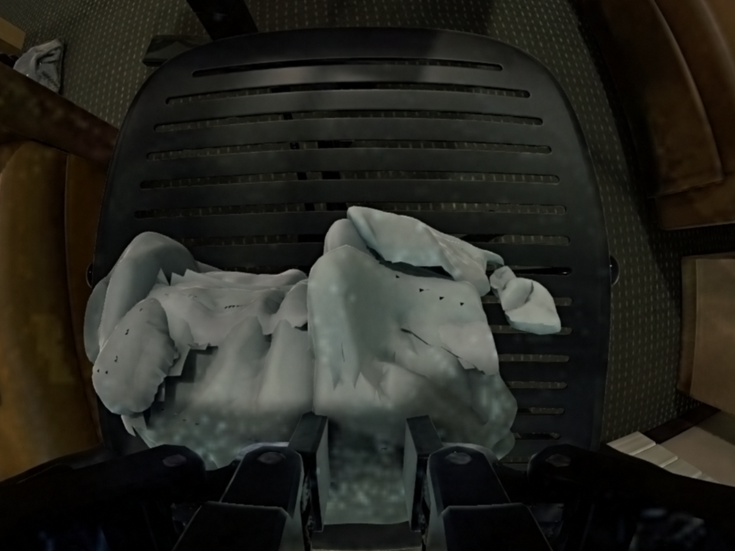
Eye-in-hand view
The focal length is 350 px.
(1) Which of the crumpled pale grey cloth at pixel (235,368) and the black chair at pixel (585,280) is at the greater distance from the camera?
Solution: black chair
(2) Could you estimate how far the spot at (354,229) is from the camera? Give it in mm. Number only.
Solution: 102
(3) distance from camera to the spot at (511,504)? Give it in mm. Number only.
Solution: 36
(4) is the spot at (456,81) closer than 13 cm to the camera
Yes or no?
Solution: No
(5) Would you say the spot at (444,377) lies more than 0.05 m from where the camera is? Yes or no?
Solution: Yes
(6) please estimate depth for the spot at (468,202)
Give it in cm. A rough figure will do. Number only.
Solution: 28
